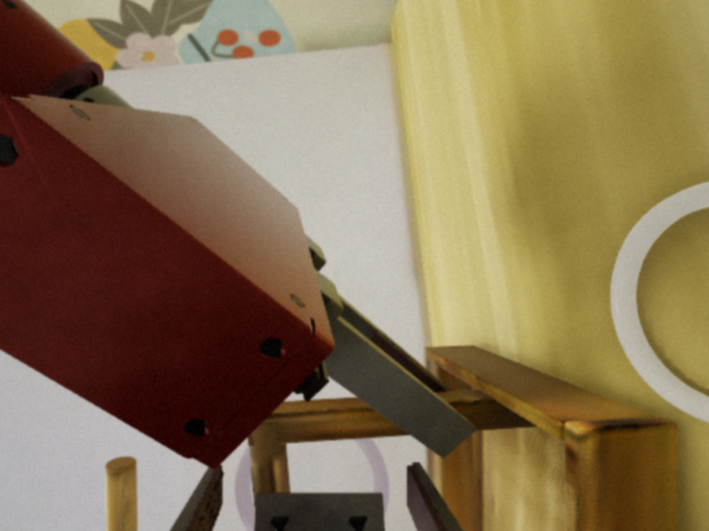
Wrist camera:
Point (274, 519) has a depth from the camera of 0.08 m.
The actual distance between point (227, 425) and point (113, 232) is close to 0.05 m.
The difference in camera distance, point (125, 470) minus point (165, 358), is 0.15 m.
From the camera's viewpoint, the closer of point (227, 425) and point (11, 231) is point (11, 231).
In this image, the depth of point (113, 232) is roughly 0.07 m.
